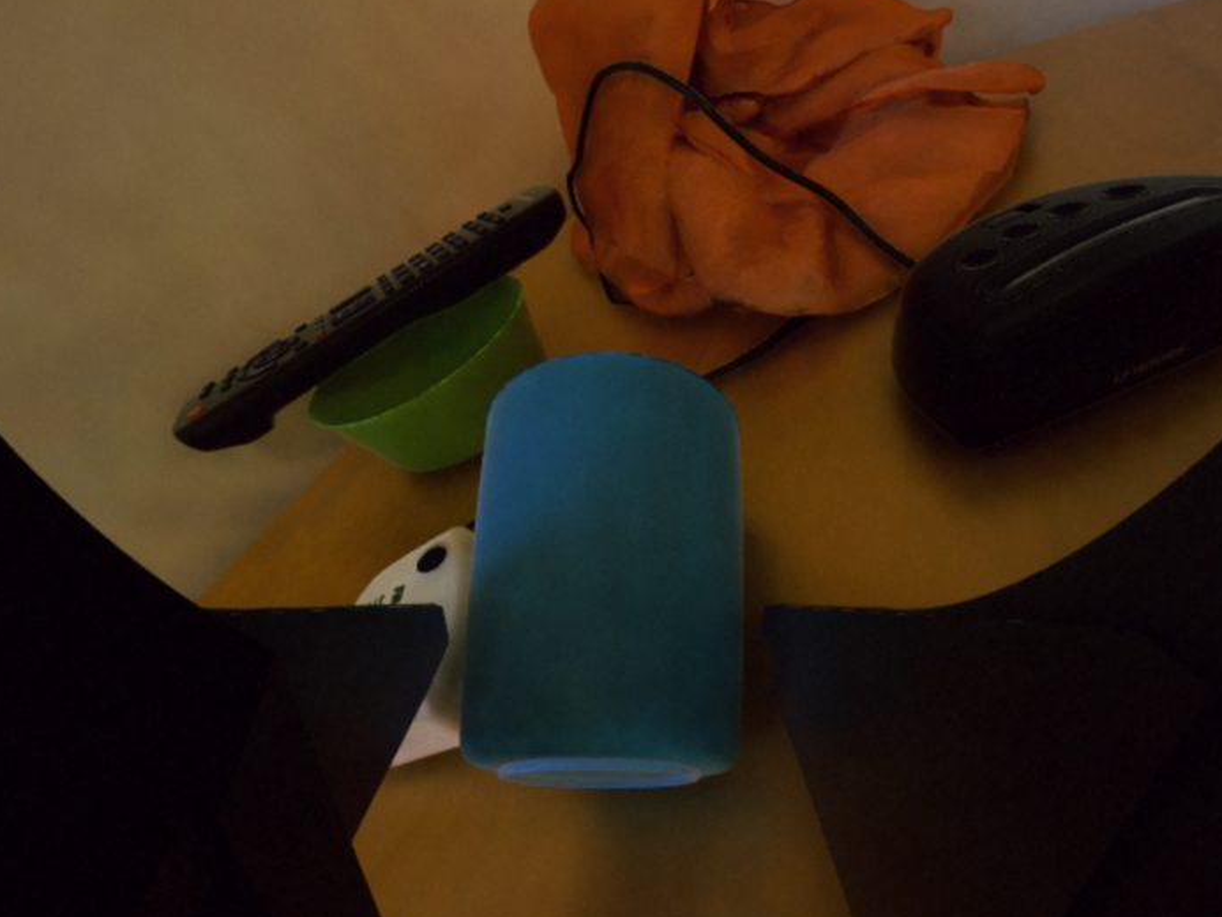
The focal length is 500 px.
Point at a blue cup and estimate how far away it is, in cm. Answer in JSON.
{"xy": [636, 538], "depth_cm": 9.8}
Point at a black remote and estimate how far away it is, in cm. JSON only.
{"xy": [279, 378], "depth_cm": 22.6}
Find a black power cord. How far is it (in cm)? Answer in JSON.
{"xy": [763, 156], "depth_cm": 21.8}
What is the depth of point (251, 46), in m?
0.281
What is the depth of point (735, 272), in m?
0.205
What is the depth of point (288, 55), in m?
0.296
